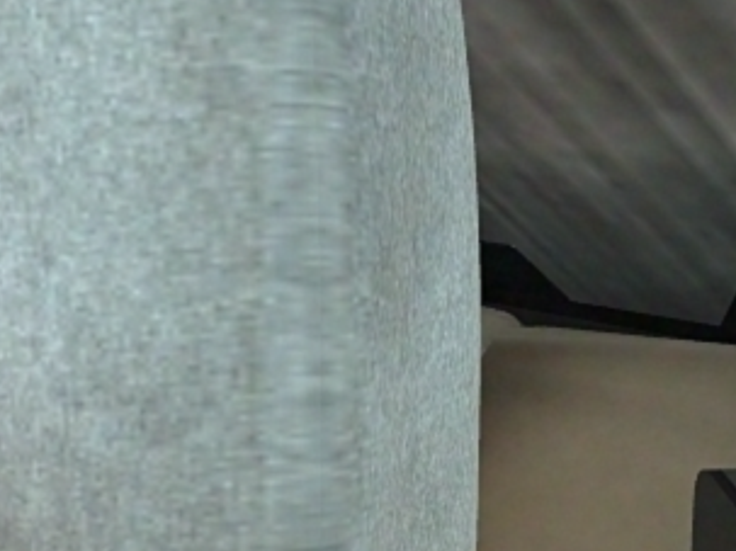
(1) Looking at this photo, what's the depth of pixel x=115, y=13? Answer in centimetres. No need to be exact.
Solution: 16 cm
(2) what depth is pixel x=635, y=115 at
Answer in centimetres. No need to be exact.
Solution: 41 cm
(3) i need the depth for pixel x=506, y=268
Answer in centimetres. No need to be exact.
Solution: 57 cm
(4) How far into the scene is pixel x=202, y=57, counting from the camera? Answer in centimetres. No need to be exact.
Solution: 16 cm
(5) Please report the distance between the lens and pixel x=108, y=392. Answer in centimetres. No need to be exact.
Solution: 17 cm
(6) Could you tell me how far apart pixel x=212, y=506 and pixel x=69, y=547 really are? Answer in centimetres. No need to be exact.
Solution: 2 cm
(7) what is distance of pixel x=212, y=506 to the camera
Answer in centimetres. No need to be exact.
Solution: 16 cm
